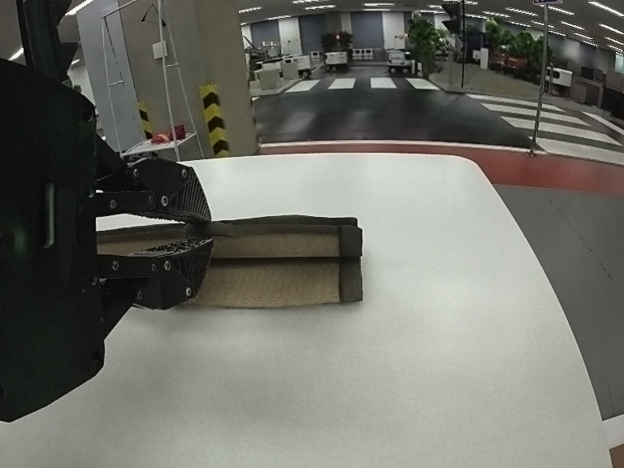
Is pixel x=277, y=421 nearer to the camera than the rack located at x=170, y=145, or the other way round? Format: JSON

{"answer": "pixel x=277, y=421"}

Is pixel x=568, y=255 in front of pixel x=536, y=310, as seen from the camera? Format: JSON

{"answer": false}

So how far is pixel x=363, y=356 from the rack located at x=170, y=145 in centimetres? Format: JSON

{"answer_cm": 208.5}

